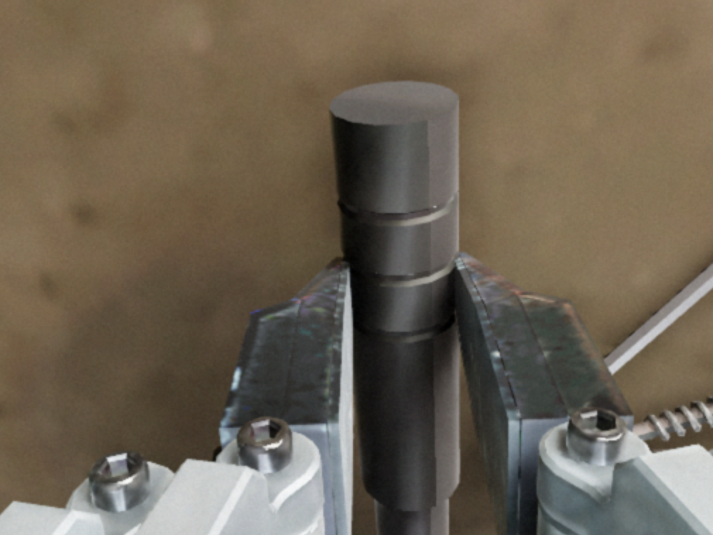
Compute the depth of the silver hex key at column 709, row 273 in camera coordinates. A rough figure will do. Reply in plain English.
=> Relative to the camera, the silver hex key at column 709, row 273 sits at a depth of 17 cm.
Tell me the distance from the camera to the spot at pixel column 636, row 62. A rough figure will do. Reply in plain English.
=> In this image, the depth of the spot at pixel column 636, row 62 is roughly 15 cm.
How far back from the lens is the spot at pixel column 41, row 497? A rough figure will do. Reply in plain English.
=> From the lens, the spot at pixel column 41, row 497 is about 21 cm away.
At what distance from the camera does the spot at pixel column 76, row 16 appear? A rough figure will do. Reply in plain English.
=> In camera coordinates, the spot at pixel column 76, row 16 has a depth of 14 cm.
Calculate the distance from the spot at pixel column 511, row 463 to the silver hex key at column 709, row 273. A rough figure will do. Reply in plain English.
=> The estimated distance from the silver hex key at column 709, row 273 to the spot at pixel column 511, row 463 is 10 cm.
